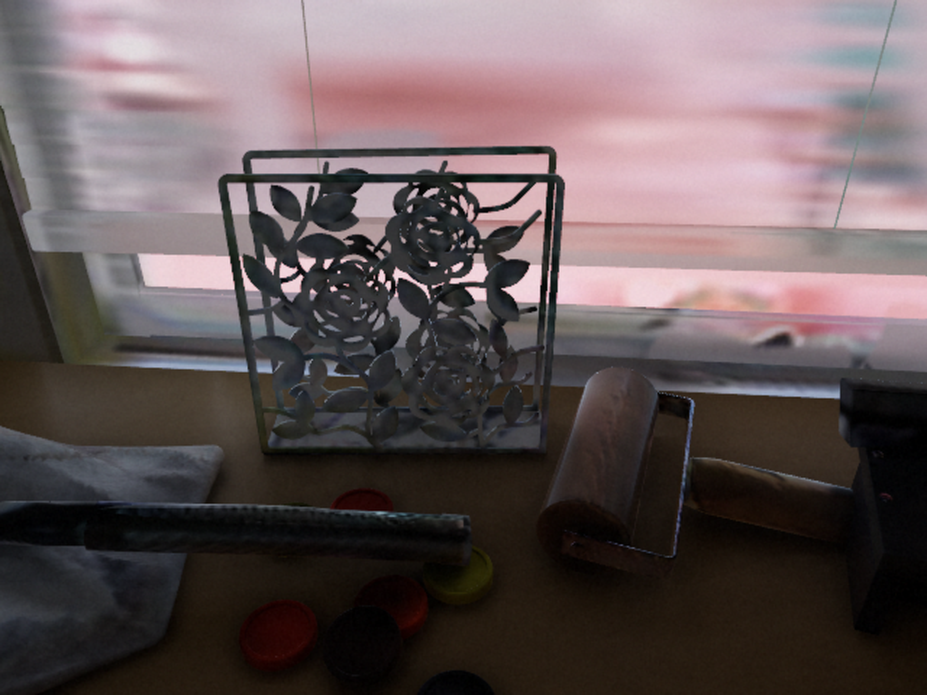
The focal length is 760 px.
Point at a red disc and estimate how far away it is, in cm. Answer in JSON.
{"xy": [267, 646], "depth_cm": 29.9}
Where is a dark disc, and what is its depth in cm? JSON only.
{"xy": [346, 647], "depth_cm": 29.5}
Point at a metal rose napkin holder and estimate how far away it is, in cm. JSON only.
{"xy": [452, 429], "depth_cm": 40.0}
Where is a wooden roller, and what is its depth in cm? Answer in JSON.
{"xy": [588, 501], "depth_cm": 31.9}
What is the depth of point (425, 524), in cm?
32.7
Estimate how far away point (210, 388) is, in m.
0.467
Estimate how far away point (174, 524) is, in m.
0.309
